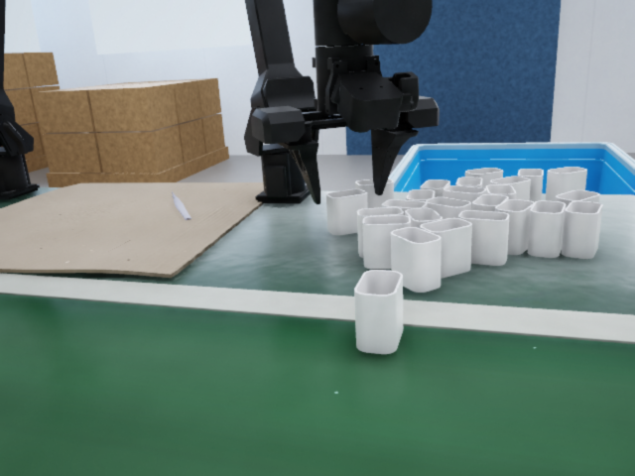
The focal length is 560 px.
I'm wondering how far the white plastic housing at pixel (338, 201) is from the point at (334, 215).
16 mm.

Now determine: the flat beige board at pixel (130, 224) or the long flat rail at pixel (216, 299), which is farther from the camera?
The flat beige board.

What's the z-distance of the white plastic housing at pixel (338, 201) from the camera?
584 mm.

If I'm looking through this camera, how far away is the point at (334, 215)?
590 mm.

